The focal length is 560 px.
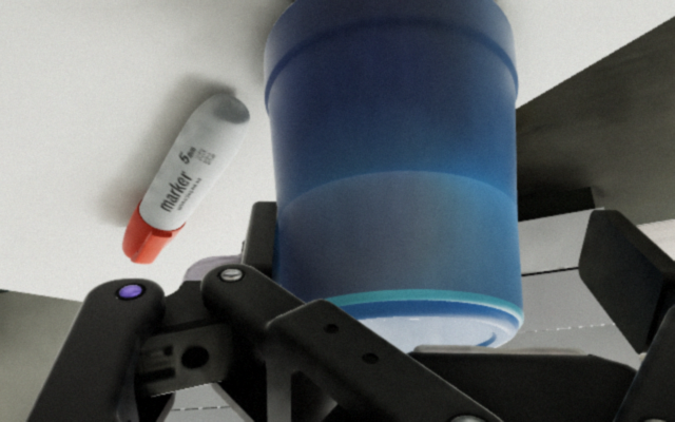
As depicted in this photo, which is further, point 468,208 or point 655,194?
point 655,194

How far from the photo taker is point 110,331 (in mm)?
94

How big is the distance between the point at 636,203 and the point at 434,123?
1754mm

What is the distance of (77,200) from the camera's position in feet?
0.85

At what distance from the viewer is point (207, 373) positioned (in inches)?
4.42

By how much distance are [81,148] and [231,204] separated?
70mm

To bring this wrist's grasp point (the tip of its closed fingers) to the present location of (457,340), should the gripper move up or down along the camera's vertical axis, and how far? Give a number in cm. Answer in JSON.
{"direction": "down", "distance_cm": 3.0}

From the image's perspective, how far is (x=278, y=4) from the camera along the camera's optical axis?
151 mm

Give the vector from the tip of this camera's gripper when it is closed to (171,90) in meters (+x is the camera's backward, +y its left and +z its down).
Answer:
(-0.014, 0.082, -0.041)

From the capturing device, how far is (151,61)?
6.76 inches

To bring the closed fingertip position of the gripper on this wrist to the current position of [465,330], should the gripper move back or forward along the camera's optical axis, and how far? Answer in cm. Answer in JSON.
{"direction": "back", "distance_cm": 4.0}

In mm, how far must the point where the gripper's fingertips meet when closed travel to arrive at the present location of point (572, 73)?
65

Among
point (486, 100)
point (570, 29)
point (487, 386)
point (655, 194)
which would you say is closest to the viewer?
point (487, 386)

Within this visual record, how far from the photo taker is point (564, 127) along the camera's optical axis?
1.29 m

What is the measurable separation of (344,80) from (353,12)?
0.71 inches

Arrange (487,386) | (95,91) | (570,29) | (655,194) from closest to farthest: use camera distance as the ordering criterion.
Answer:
(487,386) < (570,29) < (95,91) < (655,194)

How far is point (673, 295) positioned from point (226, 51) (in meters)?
0.13

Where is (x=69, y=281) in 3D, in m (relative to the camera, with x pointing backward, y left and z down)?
(-0.366, 0.175, 0.046)

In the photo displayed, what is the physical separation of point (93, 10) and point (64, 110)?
5.4 cm

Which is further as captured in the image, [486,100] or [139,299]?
[486,100]

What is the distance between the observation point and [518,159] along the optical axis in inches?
56.12

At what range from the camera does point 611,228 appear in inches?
5.73

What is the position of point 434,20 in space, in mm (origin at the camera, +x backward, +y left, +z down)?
(-134, -23, -45)

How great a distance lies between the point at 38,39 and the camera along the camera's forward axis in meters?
0.16

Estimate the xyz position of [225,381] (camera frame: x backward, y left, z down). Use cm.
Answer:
(-11.6, 2.3, 3.5)

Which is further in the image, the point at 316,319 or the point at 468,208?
the point at 468,208

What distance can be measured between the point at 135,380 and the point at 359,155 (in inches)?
2.54
